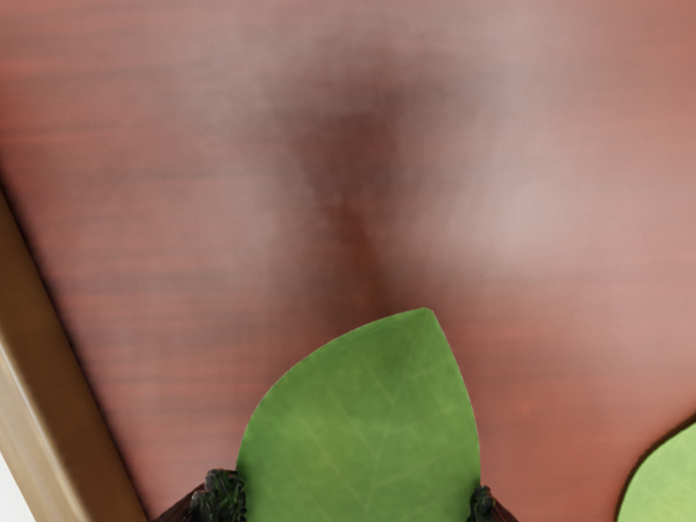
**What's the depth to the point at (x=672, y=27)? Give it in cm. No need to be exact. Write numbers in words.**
twelve centimetres

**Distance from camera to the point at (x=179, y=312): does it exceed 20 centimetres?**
no

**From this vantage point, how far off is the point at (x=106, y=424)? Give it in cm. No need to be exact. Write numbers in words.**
sixteen centimetres

